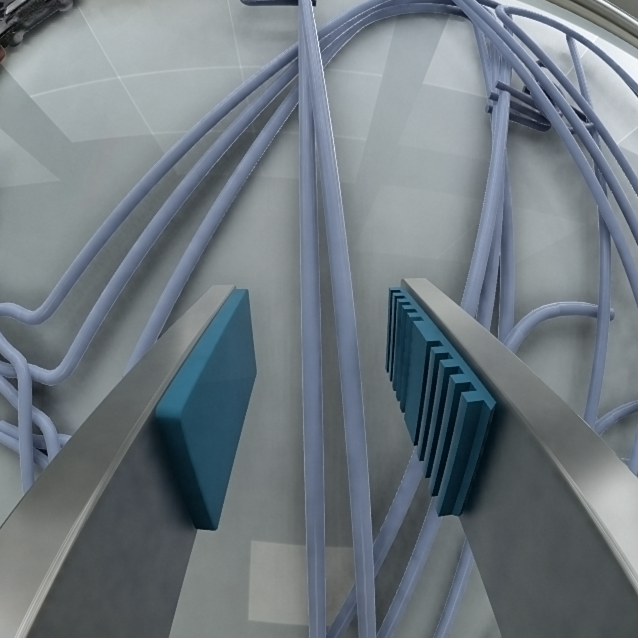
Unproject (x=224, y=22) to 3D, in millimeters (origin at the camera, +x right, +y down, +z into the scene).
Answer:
(-42, -134, 121)

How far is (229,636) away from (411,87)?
0.214 m

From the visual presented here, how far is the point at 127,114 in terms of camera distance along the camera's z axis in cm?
11.3

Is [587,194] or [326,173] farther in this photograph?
[587,194]

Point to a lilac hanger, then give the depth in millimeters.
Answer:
(364,594), 75 millimeters

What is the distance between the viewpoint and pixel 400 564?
0.095 meters

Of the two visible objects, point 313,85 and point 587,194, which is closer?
point 313,85

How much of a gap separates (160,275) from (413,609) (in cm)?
14.0

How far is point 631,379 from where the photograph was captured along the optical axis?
106 millimetres

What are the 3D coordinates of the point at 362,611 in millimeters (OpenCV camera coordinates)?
(12, 78, 74)

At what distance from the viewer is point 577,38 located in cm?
11.6

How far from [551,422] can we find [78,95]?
19.0cm

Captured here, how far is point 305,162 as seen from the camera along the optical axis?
3.71 inches

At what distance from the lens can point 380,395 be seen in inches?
4.04

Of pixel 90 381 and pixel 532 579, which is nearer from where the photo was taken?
pixel 532 579

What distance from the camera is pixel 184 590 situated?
0.091 m

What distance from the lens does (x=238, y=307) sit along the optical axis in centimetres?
6.7

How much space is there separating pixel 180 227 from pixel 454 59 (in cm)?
13.5
